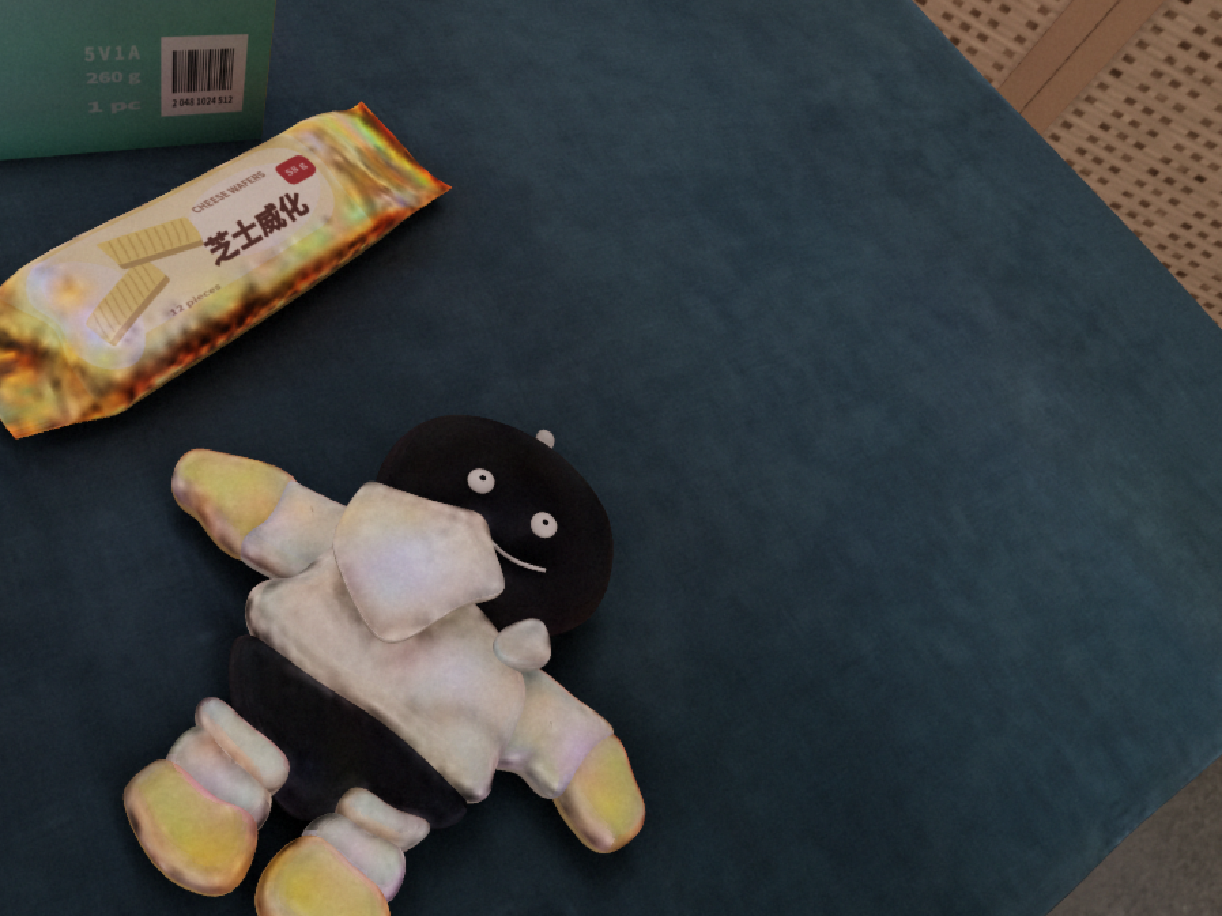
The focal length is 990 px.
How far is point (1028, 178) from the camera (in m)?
0.595
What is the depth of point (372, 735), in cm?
27.9
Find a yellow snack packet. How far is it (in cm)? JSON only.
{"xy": [52, 324], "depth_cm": 33.0}
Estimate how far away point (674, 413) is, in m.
0.418
